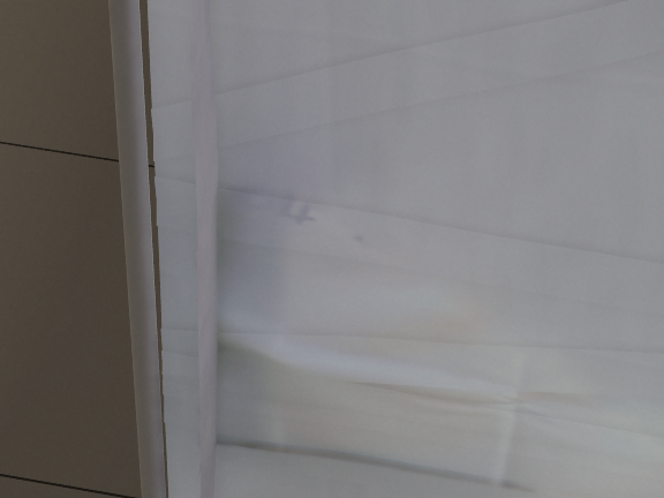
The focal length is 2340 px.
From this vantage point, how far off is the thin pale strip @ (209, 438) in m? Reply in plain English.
2.16 meters from the camera.
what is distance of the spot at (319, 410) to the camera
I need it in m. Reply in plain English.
Roughly 2.14 meters from the viewpoint.
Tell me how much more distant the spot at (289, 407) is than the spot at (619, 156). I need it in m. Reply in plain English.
by 0.30 meters
